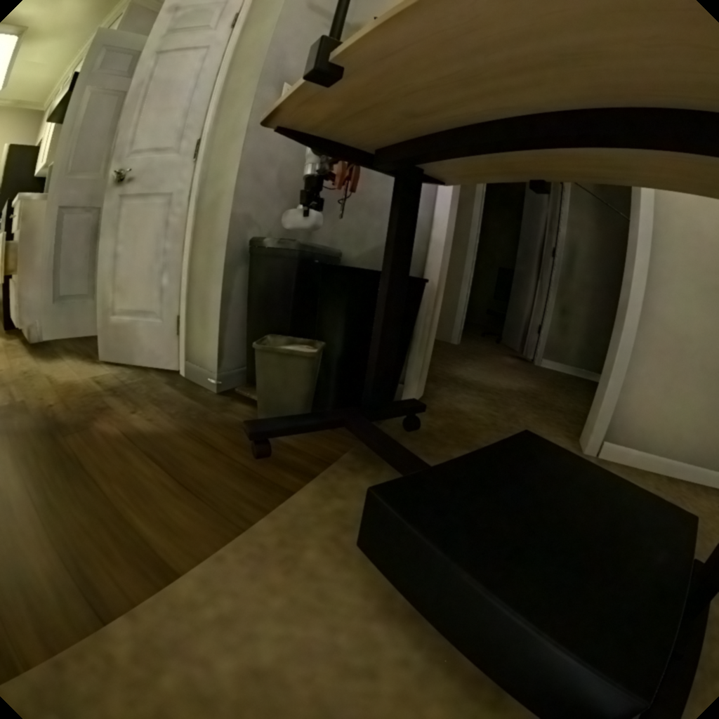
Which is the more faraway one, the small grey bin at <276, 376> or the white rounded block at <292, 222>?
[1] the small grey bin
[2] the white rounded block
2
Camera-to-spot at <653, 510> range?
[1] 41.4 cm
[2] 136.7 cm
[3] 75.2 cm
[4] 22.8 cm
1
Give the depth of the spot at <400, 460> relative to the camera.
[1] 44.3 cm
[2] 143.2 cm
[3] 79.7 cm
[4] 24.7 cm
3
